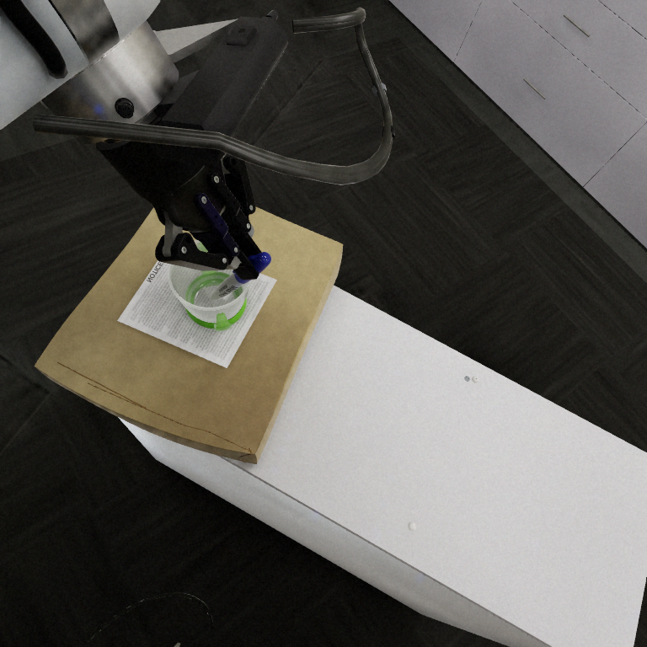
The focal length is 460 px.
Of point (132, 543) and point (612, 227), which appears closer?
point (132, 543)

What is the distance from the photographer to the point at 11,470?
1090mm

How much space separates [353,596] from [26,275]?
122.1cm

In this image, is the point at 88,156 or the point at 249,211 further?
the point at 88,156

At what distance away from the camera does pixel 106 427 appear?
116.7 cm

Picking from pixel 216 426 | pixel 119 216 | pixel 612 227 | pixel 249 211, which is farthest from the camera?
pixel 612 227

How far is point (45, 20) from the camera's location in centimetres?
18.7

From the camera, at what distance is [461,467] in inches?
24.16

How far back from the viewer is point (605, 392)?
147.5 cm

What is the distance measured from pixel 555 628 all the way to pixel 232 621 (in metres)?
0.75

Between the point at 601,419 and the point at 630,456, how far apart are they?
87.9 cm

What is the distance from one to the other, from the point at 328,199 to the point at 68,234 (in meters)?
0.83

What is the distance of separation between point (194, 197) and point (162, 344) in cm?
21.3

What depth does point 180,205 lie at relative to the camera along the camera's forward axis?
1.197 feet

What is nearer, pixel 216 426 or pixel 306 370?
pixel 216 426

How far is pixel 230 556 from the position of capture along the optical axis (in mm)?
1093

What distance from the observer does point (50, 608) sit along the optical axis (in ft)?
3.25

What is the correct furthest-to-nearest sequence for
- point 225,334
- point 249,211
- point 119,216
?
1. point 119,216
2. point 225,334
3. point 249,211

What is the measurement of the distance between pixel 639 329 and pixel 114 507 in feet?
5.68

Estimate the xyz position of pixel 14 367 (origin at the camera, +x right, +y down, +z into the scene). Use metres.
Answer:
(-0.797, 0.114, 1.190)

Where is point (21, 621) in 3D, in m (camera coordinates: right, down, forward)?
(-0.638, 0.629, 0.974)

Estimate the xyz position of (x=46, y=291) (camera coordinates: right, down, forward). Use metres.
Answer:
(-0.775, -0.088, 1.292)

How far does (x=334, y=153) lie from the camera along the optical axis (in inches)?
67.48
